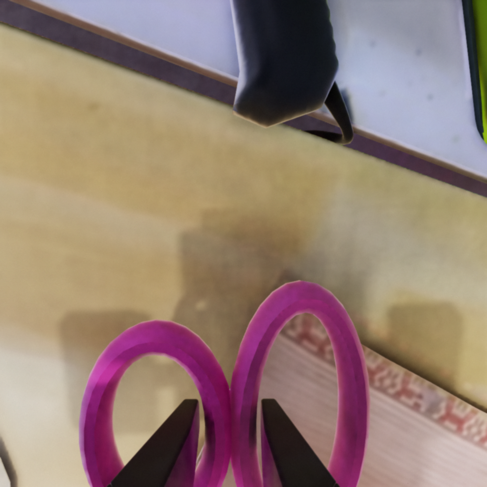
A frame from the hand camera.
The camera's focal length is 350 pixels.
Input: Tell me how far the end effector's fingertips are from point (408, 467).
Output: Approx. 133 mm
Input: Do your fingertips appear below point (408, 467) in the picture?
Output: No
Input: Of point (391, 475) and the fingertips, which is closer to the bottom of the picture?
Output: Point (391, 475)
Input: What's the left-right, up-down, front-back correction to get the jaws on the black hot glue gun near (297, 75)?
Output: 23 mm to the right; 99 mm up; 38 mm forward
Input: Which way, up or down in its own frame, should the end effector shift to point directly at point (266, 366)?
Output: Down
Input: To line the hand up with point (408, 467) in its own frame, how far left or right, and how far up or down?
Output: 90 mm to the right; 81 mm down
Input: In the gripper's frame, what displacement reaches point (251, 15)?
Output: 8 mm to the right; 116 mm up; 38 mm forward
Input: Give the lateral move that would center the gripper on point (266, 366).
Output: 16 mm to the right
